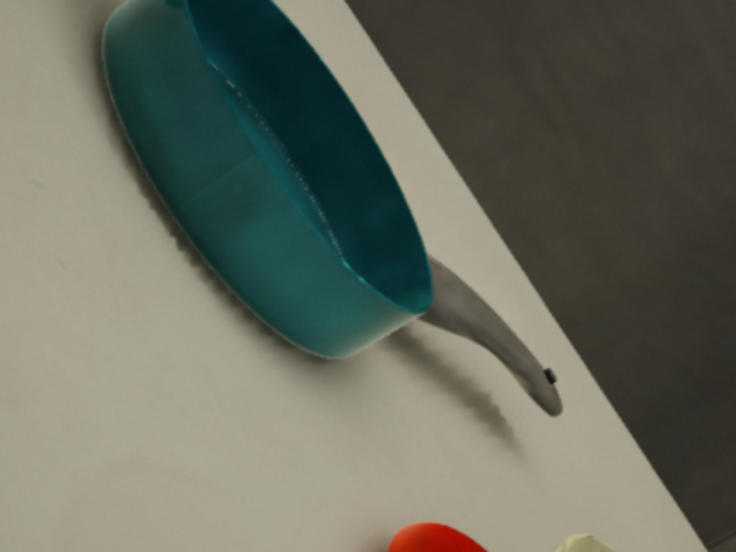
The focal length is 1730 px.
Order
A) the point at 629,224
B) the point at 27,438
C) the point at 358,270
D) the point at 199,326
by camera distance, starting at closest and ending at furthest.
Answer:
the point at 27,438 < the point at 199,326 < the point at 358,270 < the point at 629,224

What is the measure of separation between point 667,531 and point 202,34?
30.8 cm

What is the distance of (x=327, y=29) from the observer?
2.207 feet

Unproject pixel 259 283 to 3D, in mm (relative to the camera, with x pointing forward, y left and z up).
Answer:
(419, 26, -2)

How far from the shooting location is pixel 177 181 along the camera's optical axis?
16.27 inches

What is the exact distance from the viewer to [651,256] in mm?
895

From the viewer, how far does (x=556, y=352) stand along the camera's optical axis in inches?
27.57

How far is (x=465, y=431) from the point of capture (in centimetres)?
53.0

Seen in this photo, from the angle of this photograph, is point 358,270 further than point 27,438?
Yes

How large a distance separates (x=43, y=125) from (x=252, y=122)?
0.437ft

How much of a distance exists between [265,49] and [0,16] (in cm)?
12.2

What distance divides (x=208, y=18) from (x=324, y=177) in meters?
0.059

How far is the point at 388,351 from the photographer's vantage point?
509 millimetres

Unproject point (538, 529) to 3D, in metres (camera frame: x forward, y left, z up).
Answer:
(0.538, -0.053, -0.079)

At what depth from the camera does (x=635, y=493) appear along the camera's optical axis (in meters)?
0.680

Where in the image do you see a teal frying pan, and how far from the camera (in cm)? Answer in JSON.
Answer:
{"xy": [202, 118], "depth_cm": 41.0}

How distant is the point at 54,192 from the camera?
0.369m

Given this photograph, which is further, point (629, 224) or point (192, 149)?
point (629, 224)
